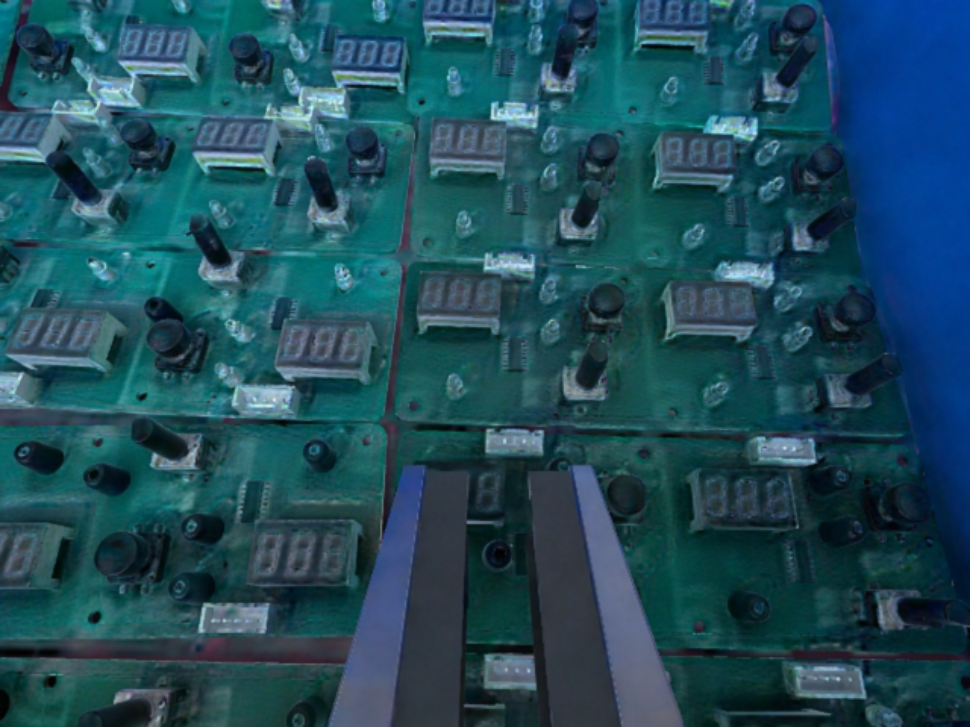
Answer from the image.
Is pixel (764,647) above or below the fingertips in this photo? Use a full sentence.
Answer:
In the photo, pixel (764,647) is below the fingertips.
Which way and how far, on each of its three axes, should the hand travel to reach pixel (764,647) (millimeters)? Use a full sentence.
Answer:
The move is 64 millimeters to the right, 47 millimeters down and 5 millimeters forward.
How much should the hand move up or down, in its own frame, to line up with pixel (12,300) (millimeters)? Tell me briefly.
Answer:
Nudge it 12 millimeters up.
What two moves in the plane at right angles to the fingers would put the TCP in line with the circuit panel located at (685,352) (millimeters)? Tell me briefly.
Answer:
Shift 55 millimeters to the right and 1 millimeter up.
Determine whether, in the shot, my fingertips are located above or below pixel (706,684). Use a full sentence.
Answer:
In the shot, the fingertips are above pixel (706,684).
